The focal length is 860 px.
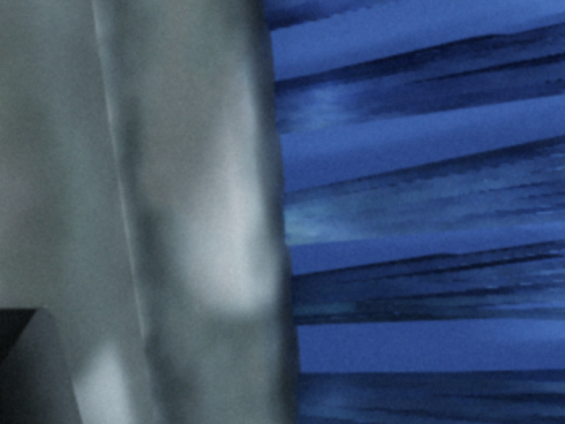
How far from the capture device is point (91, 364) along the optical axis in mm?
125

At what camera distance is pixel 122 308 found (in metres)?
0.121

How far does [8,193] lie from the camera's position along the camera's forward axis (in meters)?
0.110

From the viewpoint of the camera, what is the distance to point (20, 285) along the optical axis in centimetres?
11.6

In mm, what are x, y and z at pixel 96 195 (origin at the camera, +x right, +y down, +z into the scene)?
(-22, -2, 112)

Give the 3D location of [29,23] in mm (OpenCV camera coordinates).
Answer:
(-27, -21, 100)

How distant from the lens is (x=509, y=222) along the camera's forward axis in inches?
2.37

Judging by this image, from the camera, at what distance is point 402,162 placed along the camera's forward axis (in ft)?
0.219

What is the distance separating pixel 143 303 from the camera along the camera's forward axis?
2.63 inches

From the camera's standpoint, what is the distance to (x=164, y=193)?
62 millimetres

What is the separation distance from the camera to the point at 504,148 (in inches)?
2.47
